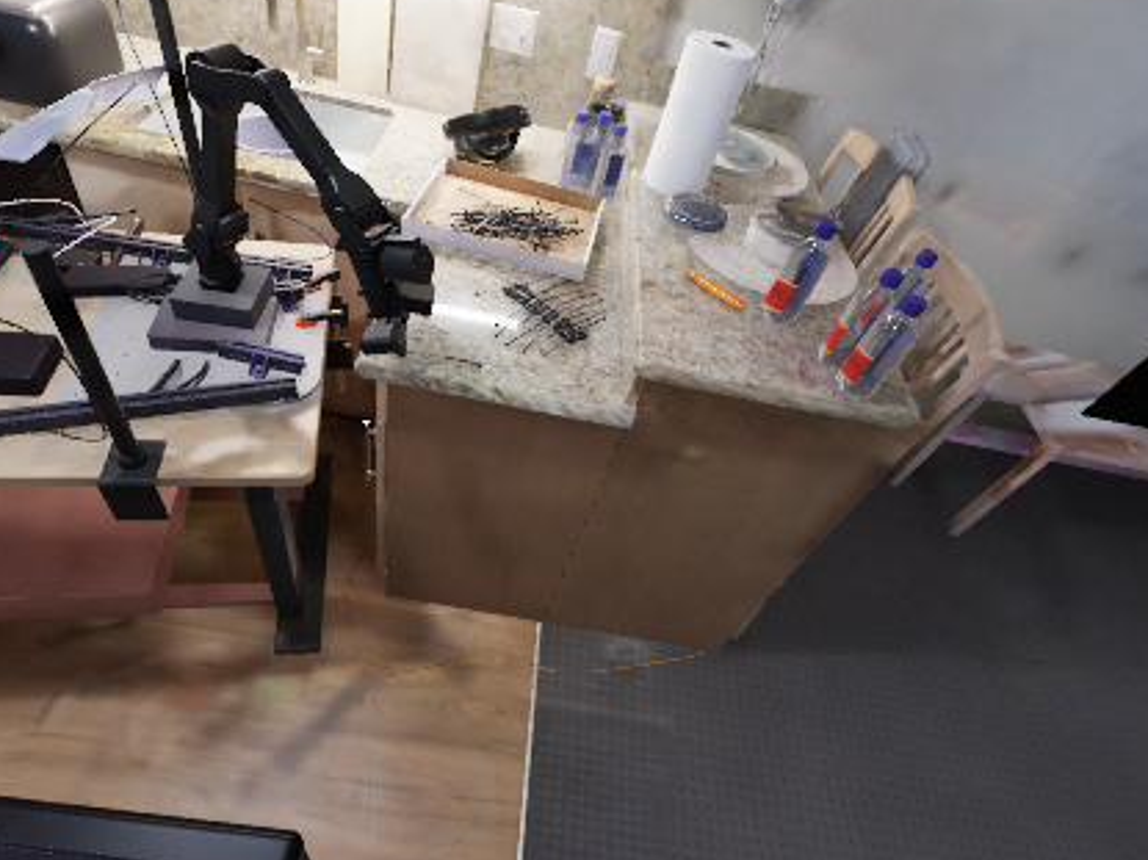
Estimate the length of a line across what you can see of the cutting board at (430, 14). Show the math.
Real size ≈ 23.7 cm
Opposite edges: (395, 9), (486, 22)
Apparent size = √((486 - 395)² + (22 - 9)²) = 92 px
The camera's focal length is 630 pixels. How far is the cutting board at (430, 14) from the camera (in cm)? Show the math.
Distance from the camera = focal length · real size / apparent size = 630 · 23.7 / 92 = 162.3 cm
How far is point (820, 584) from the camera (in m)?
2.044
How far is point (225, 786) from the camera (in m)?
1.404
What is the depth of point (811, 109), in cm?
176.8
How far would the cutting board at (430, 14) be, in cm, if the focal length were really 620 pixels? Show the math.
Distance from the camera = focal length · real size / apparent size = 620 · 23.7 / 92 = 159.7 cm
